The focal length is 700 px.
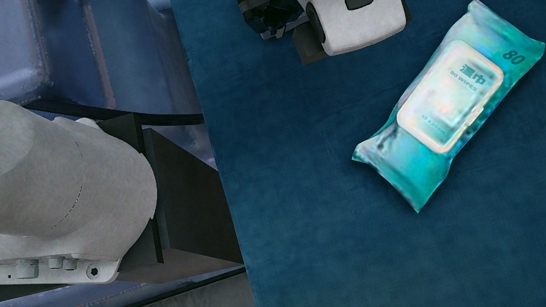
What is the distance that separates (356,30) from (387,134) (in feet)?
0.641

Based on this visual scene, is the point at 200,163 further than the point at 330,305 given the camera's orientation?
Yes

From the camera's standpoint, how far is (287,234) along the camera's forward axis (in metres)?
0.741

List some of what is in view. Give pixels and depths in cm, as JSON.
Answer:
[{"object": "teal wet wipes pack", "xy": [407, 137], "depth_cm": 68.6}]

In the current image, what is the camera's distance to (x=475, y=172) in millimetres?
714

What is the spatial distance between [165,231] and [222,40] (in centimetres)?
22.5

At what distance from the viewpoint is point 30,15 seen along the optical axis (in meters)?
0.845

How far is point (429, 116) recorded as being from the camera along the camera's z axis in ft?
2.234

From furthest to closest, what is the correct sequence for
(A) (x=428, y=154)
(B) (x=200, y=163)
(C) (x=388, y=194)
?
(B) (x=200, y=163)
(C) (x=388, y=194)
(A) (x=428, y=154)

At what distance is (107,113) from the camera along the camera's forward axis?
0.891 meters

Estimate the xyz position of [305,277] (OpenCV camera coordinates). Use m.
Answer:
(0.033, 0.128, 0.728)

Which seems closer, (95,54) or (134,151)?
(134,151)

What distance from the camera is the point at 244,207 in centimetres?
75.7

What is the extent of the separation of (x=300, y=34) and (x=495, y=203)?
295 mm

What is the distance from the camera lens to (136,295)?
123.9cm

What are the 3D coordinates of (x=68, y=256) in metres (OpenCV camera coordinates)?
(-0.208, 0.105, 0.716)

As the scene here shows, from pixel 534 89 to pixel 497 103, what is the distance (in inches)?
2.54
